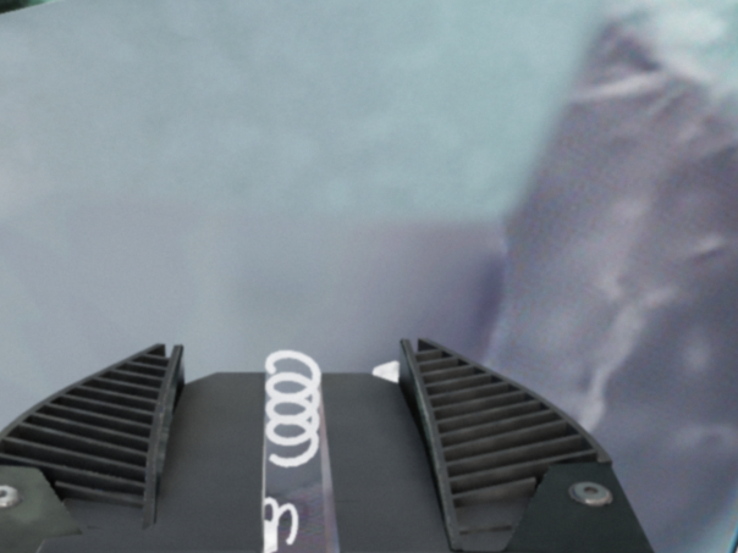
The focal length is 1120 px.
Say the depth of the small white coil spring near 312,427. About 7.7 inches
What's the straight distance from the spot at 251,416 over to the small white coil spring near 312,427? About 0.9 inches
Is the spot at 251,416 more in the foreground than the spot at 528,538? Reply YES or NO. NO
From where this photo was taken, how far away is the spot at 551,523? About 5.6 inches
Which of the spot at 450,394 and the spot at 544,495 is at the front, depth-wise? The spot at 544,495
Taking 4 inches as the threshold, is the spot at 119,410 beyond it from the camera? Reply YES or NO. YES
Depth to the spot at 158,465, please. About 6.0 inches
